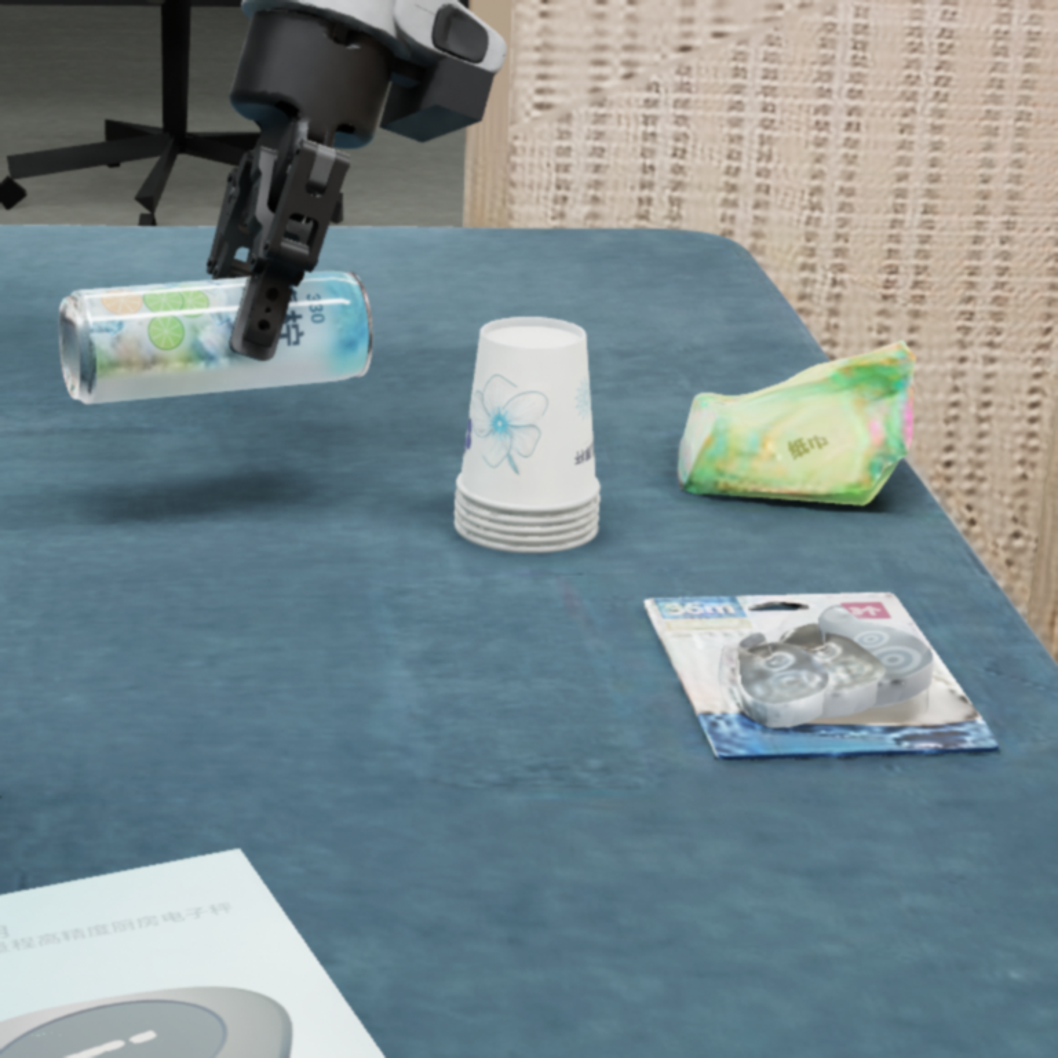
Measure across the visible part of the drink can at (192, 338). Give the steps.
Physical size ≈ 15.4 cm
Edges: (59, 349), (371, 324)
Size in pixels = √((371 − 59)² + (349 − 324)²) = 313 px
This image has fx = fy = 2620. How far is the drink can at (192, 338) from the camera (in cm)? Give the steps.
Depth = focal length × physical size ÷ size in pixels = 2620 × 15.4 ÷ 313 = 128.9 cm
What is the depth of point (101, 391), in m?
1.263
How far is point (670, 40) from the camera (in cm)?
187.9
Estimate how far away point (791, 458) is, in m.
1.362
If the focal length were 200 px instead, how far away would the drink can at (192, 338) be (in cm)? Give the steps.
Depth = focal length × physical size ÷ size in pixels = 200 × 15.4 ÷ 313 = 9.8 cm
